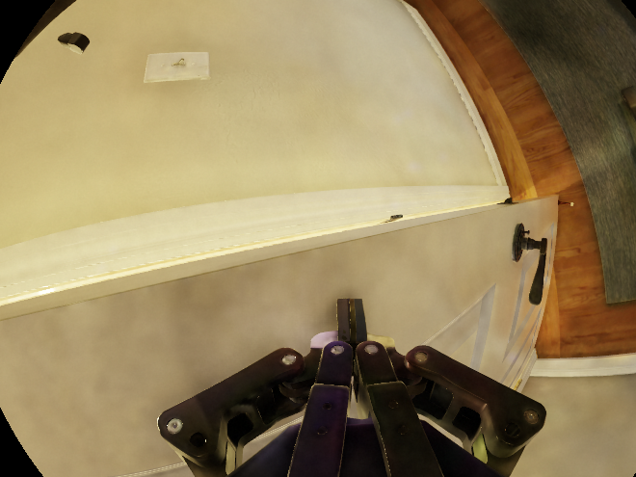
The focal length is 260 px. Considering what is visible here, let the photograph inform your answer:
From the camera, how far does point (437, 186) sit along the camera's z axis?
636mm

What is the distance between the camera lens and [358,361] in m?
0.085

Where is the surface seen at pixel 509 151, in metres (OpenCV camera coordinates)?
(0.924, -0.437, 0.967)

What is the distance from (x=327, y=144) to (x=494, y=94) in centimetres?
111.6

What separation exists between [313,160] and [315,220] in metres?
0.122

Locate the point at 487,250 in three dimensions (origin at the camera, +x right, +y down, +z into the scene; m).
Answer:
(0.191, 0.012, 0.249)

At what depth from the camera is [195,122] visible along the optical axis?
37.0 cm

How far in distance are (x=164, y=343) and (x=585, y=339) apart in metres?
1.538

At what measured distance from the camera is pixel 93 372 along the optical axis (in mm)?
70

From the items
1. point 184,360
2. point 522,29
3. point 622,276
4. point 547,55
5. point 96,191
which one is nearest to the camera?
point 184,360

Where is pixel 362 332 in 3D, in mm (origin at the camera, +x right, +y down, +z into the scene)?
(19, 41, 104)

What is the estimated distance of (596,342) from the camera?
0.630 metres

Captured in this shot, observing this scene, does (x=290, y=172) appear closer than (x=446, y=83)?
Yes

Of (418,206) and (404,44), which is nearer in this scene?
(418,206)

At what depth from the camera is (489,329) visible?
300mm

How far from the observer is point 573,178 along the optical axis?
27.92 inches

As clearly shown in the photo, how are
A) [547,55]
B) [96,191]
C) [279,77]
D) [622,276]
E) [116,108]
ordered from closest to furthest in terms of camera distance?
[96,191] < [116,108] < [279,77] < [622,276] < [547,55]

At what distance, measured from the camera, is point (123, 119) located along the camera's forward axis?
0.308m

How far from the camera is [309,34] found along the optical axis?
22.07 inches

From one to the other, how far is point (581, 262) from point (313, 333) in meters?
1.325

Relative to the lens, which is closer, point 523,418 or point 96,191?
point 523,418

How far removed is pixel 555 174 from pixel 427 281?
1197 millimetres

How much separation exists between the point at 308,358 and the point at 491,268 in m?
0.278
